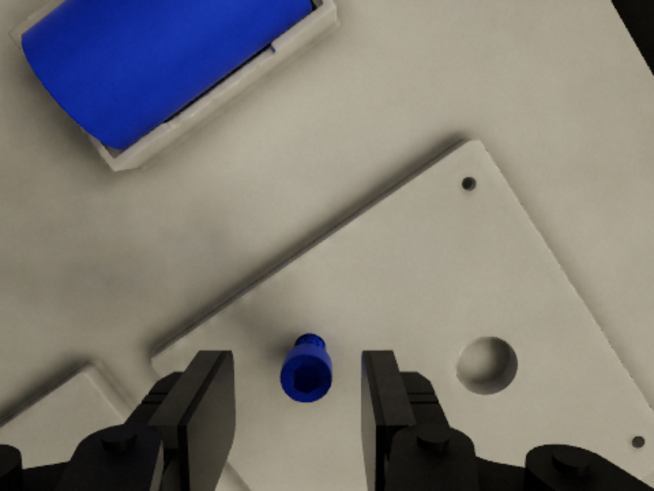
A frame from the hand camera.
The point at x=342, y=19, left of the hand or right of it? Right.
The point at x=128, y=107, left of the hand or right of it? Left.
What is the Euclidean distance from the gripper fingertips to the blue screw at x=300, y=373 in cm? 2.1 cm.
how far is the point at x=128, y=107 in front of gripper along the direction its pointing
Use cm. 1.5 cm.
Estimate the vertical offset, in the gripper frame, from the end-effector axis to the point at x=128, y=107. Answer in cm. Up 6.3 cm.
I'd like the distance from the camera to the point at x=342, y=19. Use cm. 15.1 cm.
